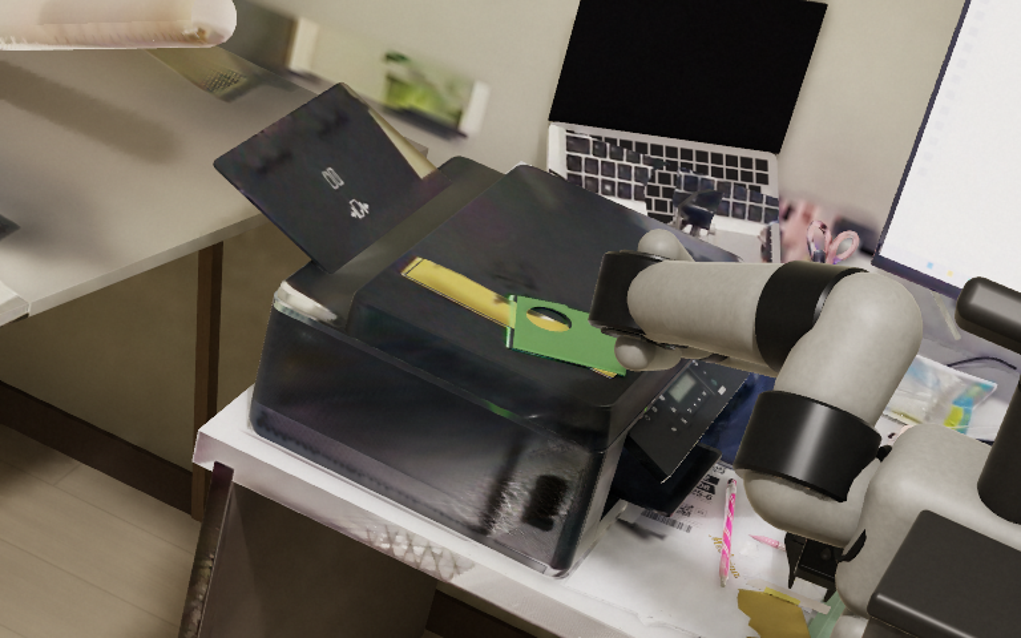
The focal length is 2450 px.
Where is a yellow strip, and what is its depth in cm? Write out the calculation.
Location: (464, 293)
Endpoints: (416, 265), (515, 315)
Apparent span = √((515 − 416)² + (315 − 265)²) = 111 px
Real span ≈ 11.4 cm
Depth = focal length × real span ÷ apparent span = 2450 × 11.4 ÷ 111 = 251.6 cm
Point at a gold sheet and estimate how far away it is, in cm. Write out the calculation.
Location: (761, 608)
Endpoints: (744, 613), (806, 623)
Apparent span = √((806 − 744)² + (623 − 613)²) = 63 px
Real span ≈ 6.3 cm
Depth = focal length × real span ÷ apparent span = 2450 × 6.3 ÷ 63 = 245.0 cm
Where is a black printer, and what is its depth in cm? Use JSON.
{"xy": [392, 356], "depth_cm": 233.5}
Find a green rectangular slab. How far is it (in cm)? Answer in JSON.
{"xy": [590, 352], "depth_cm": 234.1}
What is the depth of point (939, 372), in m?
2.842
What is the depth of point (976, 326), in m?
1.695
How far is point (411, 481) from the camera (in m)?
2.384
